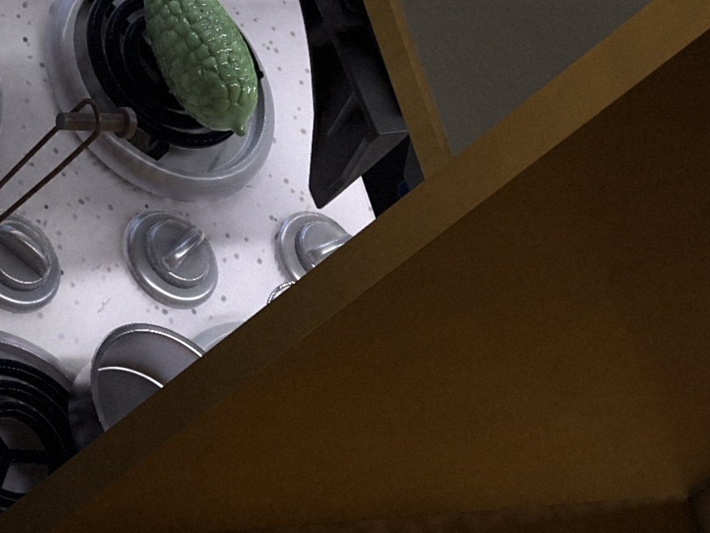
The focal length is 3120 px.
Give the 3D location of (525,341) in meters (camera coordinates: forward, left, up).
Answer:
(1.131, -0.062, -0.027)

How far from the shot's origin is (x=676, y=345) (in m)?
1.19

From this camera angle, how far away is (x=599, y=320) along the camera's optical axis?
113.5cm

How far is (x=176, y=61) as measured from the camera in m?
1.50

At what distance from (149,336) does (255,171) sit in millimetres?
161

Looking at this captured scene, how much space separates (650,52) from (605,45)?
1.9 cm

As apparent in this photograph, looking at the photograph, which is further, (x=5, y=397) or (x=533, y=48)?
(x=5, y=397)

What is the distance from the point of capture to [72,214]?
4.833 feet

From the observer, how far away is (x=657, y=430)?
51.04 inches

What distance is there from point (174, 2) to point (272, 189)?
4.43 inches

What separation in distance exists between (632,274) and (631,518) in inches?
11.94

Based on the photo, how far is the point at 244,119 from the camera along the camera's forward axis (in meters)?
1.51

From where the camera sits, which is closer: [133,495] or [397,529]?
[133,495]

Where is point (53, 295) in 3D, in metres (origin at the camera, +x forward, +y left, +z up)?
(1.437, 0.139, -0.013)

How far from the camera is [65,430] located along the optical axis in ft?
4.55

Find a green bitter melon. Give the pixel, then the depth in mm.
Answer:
[209, 75], 1495 mm

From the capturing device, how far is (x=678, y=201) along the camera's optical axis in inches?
41.03

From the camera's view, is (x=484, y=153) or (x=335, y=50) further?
(x=335, y=50)
